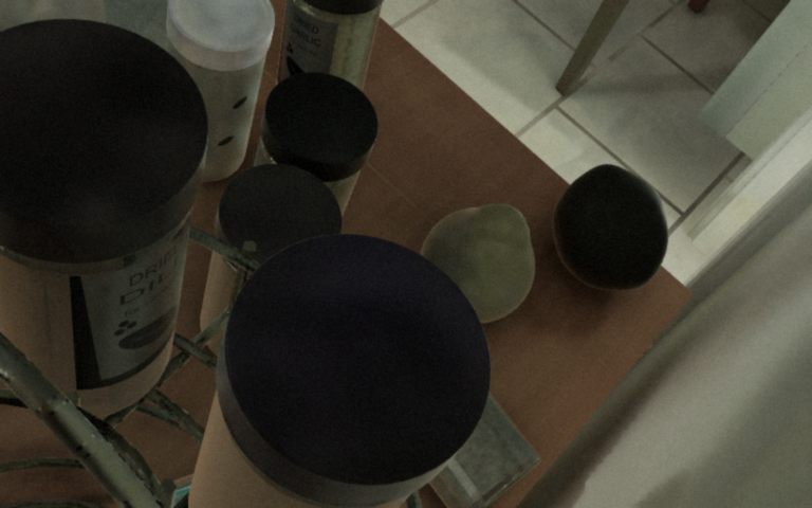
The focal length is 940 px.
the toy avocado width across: 0.055 m
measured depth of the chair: 1.643 m
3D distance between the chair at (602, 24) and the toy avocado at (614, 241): 1.306 m
